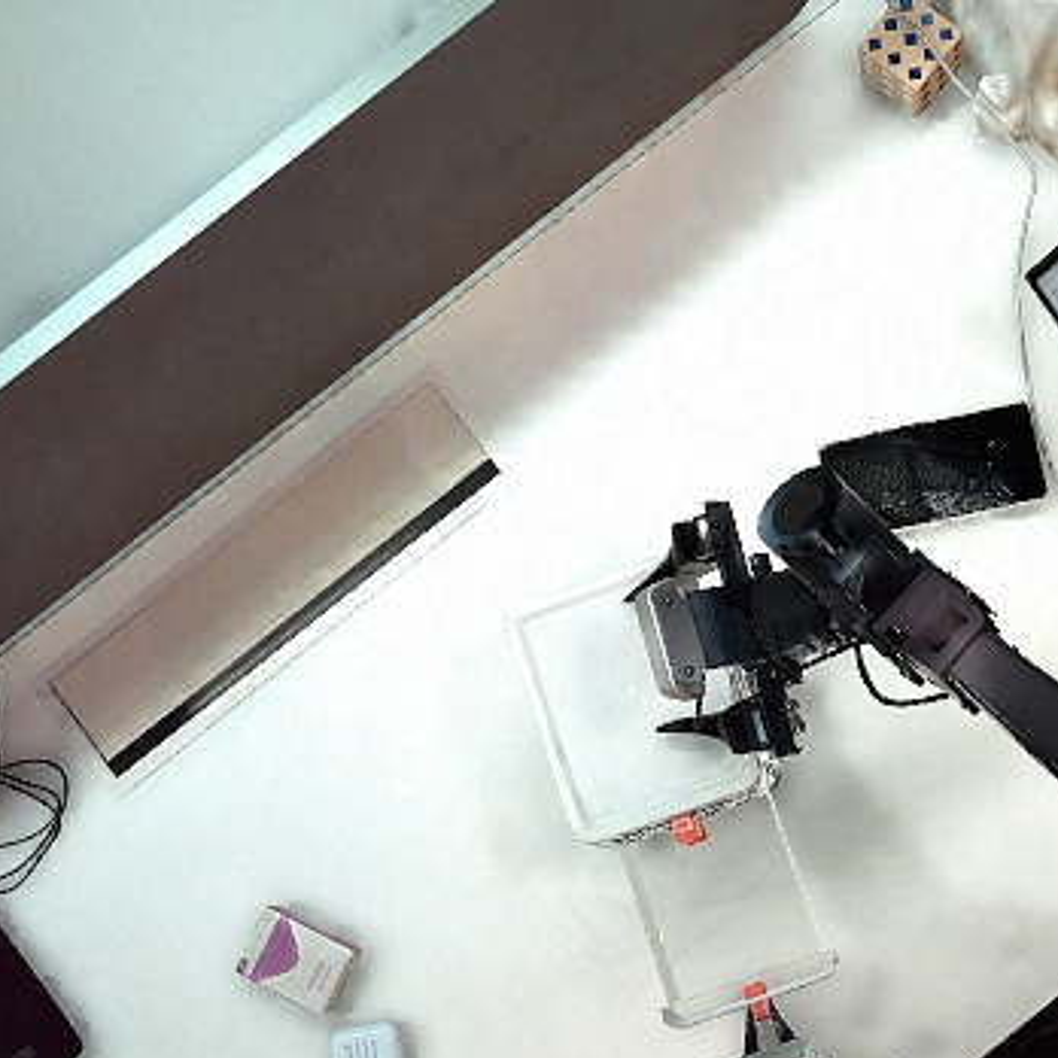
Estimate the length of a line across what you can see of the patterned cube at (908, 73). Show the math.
True size ≈ 7.2 cm
Opposite edges: (868, 33), (933, 98)
Size in the image = √((933 − 868)² + (98 − 33)²) = 92 px
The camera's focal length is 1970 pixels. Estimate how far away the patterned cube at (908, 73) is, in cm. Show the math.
Depth = focal length × true size ÷ size in the image = 1970 × 7.2 ÷ 92 = 154.2 cm
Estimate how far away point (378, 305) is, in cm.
145.2
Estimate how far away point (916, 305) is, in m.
1.514
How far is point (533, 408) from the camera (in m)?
1.523
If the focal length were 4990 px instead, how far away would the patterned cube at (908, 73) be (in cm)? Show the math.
Depth = focal length × true size ÷ size in the image = 4990 × 7.2 ÷ 92 = 390.5 cm
